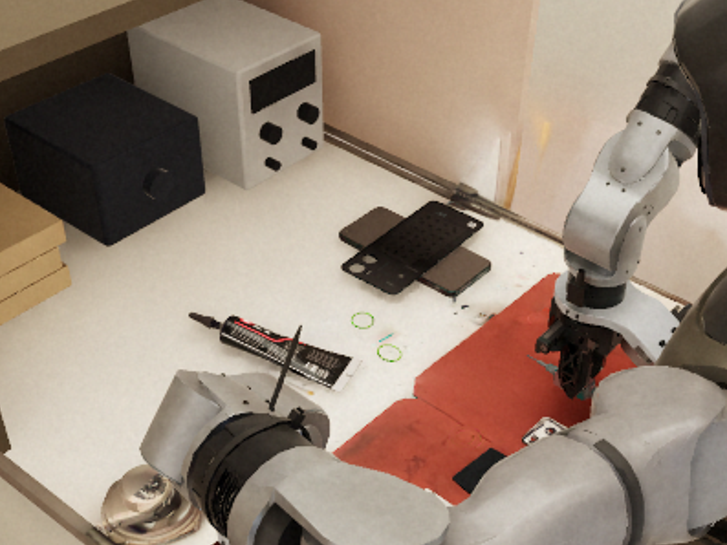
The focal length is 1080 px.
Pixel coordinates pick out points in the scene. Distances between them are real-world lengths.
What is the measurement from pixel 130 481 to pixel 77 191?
0.385m

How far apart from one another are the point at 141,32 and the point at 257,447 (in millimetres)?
829

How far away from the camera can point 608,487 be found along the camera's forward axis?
1.589 feet

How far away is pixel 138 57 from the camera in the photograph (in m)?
1.250

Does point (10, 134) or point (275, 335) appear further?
point (10, 134)

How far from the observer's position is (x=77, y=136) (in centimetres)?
113.4

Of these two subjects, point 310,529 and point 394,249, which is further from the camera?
point 394,249

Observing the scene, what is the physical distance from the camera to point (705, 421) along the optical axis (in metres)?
0.519

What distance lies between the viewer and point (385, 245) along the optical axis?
3.733 ft

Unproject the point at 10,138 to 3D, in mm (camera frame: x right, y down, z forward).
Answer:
(-370, -141, 1173)

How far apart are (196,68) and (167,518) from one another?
53.2cm

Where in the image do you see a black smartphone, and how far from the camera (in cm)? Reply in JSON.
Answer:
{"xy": [460, 269], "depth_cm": 110.9}

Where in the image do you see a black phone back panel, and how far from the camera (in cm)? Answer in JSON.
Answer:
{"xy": [440, 227], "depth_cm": 116.5}

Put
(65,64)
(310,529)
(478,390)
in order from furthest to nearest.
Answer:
(65,64) > (478,390) > (310,529)

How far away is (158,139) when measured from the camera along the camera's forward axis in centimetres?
113.8

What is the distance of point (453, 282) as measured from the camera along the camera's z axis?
109.2 centimetres

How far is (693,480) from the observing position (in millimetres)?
529

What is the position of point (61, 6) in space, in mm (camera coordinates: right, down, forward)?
(-184, -163, 681)

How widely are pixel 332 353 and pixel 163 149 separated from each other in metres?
0.304
